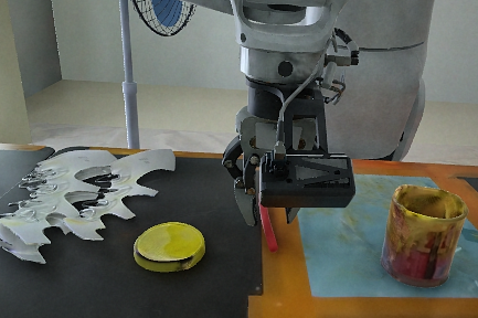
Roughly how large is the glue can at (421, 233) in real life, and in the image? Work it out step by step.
Real size ≈ 9.6 cm
Endpoints: (407, 284), (434, 188)
Size in pixels = √((434 - 407)² + (284 - 188)²) = 100 px
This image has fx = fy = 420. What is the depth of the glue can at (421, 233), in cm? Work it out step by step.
Distance = focal length · real size / size in pixels = 420 · 9.6 / 100 = 40.3 cm
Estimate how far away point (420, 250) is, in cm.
37.0
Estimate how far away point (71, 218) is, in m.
0.43
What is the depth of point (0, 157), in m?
0.58
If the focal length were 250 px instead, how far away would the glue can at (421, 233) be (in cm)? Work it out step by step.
Distance = focal length · real size / size in pixels = 250 · 9.6 / 100 = 24.0 cm
